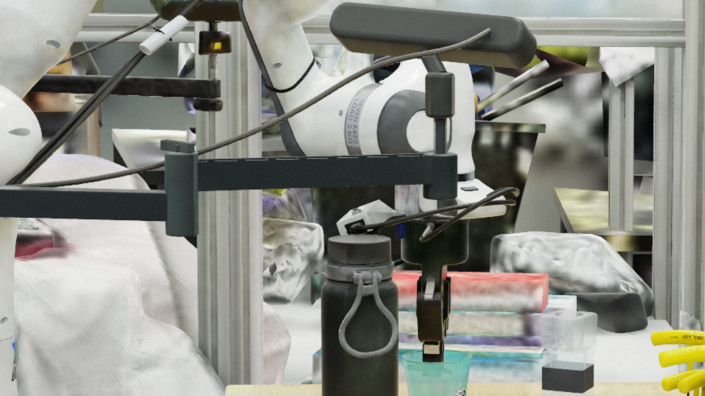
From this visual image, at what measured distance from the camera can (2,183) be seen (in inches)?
90.05

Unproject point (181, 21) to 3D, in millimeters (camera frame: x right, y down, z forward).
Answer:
(-158, -164, 2351)

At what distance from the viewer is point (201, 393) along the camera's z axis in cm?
309.9

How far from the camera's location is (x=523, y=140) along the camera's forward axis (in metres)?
3.899

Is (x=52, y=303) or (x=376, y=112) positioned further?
(x=52, y=303)

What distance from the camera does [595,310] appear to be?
12.053 ft

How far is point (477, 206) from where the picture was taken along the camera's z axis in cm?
269.2

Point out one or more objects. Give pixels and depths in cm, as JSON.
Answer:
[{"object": "black water bottle", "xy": [373, 323], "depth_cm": 266.5}, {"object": "book", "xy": [460, 339], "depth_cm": 328.6}, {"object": "clear plastic container", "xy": [568, 356], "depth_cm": 268.9}]

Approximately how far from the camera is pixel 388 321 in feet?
8.777

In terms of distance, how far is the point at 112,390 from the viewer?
3.072m

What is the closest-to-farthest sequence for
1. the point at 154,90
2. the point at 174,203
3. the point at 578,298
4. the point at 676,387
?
1. the point at 174,203
2. the point at 676,387
3. the point at 154,90
4. the point at 578,298

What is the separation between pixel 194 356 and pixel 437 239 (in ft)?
1.522

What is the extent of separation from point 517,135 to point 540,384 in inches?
34.43

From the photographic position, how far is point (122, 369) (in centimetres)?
307.7

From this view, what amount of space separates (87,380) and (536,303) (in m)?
0.609

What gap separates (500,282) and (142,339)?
1.646 feet

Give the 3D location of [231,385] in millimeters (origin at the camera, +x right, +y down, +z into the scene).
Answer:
(-146, 228, 3083)

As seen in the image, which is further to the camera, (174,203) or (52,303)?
(52,303)
